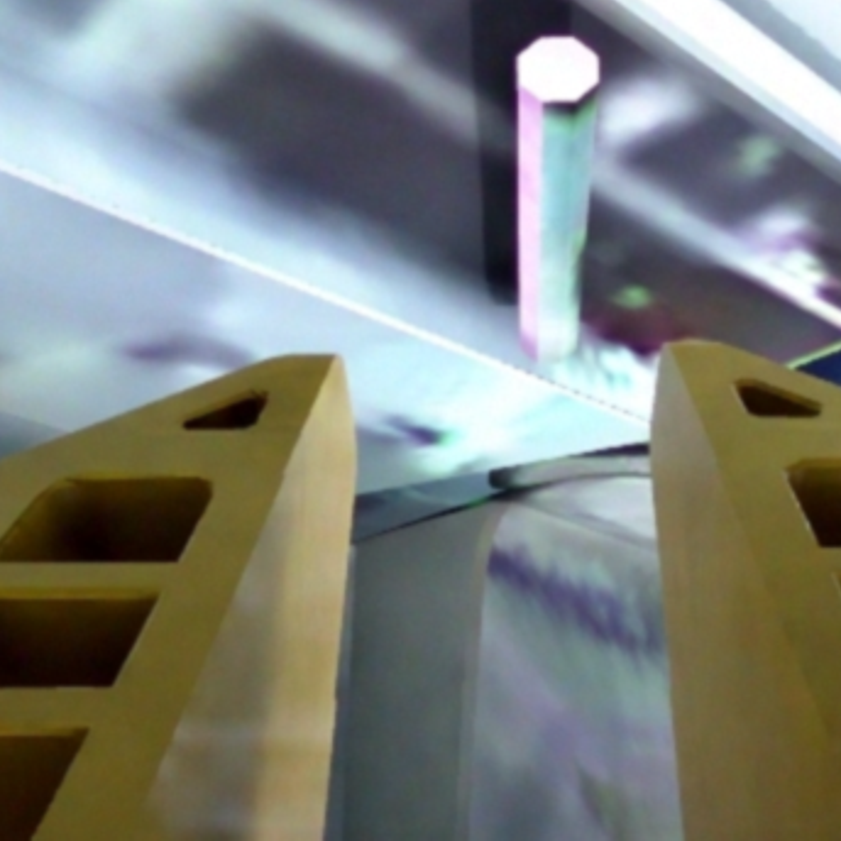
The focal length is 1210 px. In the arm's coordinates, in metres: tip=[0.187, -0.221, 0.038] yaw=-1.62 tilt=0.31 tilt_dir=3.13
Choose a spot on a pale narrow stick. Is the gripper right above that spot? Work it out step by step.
Pale narrow stick: at (548, 321)
Where the gripper would land: (503, 62)
Error right in the image ≈ 0.005 m
Error up in the image ≈ -0.038 m
Image right, in the arm's axes = (cos(yaw), sin(yaw)) = (cos(-1.62), sin(-1.62)) = (-0.049, -0.999)
Image up, in the arm's axes = (-sin(yaw), cos(yaw)) = (0.999, -0.049)
Move = error right × image right + error up × image up = 0.005 × (-0.049, -0.999) + (-0.038) × (0.999, -0.049) = (-0.038, -0.003) m
Goal = tip + move = (0.187, -0.221) + (-0.038, -0.003) = (0.149, -0.224) m
Distance to move = √((-0.038)² + (-0.003)²) = 0.038 m
Lined up (within 0.02 m)? 0.038 ≥ 0.02, so no
